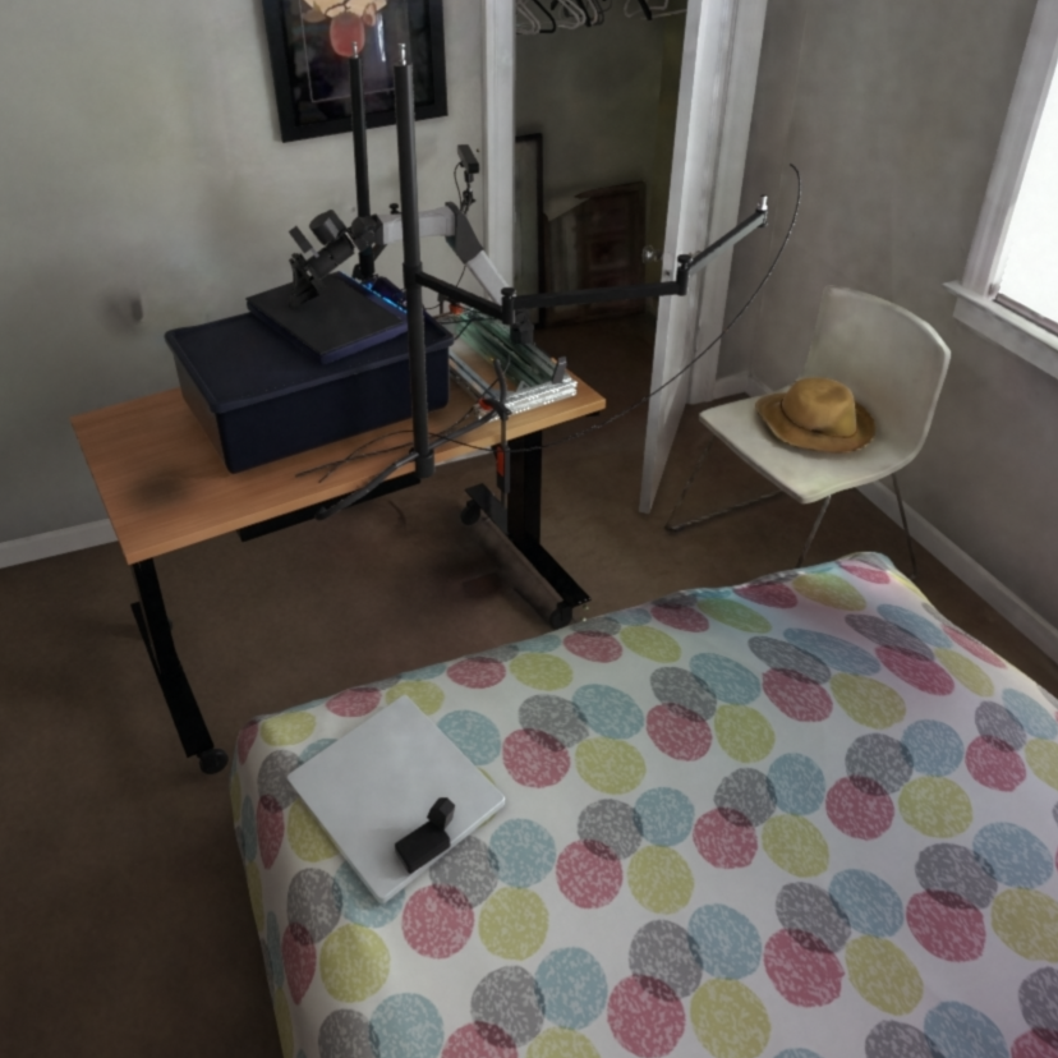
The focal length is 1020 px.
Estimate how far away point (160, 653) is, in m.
2.642
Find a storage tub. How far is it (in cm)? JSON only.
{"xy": [322, 408], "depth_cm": 233.2}
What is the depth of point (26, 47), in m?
2.563
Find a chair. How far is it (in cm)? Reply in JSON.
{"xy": [893, 353], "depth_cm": 282.8}
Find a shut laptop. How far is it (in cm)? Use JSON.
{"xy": [377, 794], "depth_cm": 196.2}
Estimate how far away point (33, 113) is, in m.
2.648
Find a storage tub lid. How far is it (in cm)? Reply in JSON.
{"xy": [231, 364], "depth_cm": 235.5}
